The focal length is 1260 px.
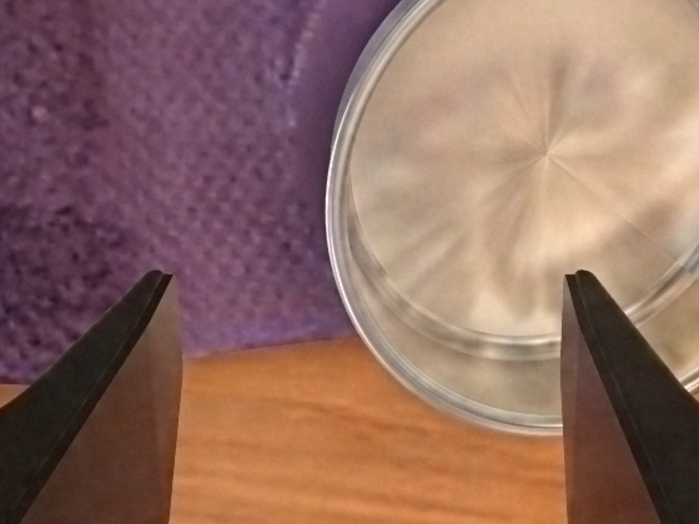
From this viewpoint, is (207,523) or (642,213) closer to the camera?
(642,213)

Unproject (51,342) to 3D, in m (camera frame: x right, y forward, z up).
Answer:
(-0.063, 0.270, -0.017)

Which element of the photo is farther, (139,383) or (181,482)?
(181,482)

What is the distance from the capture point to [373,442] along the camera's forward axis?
28.9 cm

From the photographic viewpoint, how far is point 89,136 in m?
0.251

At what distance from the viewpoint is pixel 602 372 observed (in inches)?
4.15

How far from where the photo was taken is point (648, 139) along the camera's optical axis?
0.252 meters

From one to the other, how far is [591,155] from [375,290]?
0.168 feet

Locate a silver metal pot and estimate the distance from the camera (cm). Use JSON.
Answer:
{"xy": [529, 115], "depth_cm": 24.5}

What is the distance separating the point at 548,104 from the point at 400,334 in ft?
0.176

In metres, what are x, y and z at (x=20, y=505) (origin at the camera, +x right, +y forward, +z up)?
(-0.023, 0.089, -0.017)

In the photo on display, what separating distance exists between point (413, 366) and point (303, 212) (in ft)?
0.137

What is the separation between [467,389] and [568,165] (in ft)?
0.163

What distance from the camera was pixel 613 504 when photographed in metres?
0.100

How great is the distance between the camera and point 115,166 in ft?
0.830

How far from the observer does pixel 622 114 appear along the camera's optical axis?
0.817 ft

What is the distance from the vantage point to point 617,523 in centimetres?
9.9

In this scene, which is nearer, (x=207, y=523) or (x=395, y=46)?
(x=395, y=46)
